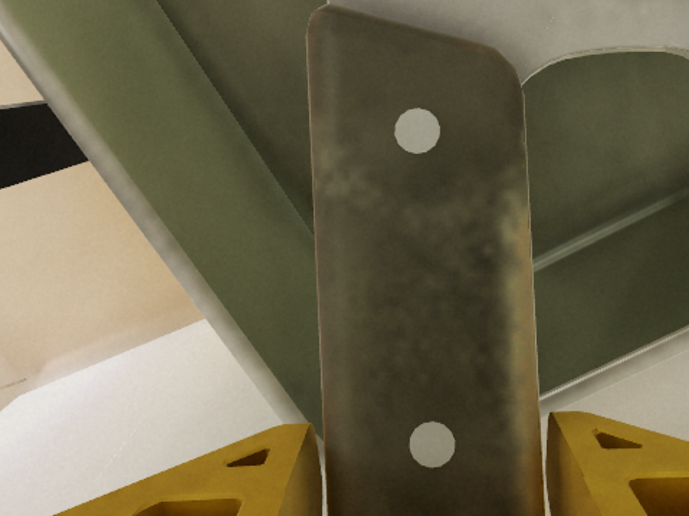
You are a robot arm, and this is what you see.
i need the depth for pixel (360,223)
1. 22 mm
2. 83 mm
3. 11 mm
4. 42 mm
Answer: 2. 83 mm
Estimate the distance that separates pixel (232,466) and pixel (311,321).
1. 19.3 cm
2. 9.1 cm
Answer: 2. 9.1 cm
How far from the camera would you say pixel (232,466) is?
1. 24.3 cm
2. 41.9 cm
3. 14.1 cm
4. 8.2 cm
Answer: 4. 8.2 cm
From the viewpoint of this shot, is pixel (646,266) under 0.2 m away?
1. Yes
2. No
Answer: 1. Yes
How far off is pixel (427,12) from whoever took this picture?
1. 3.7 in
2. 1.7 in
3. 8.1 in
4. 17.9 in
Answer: 1. 3.7 in
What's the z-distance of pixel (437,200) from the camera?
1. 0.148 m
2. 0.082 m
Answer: 2. 0.082 m
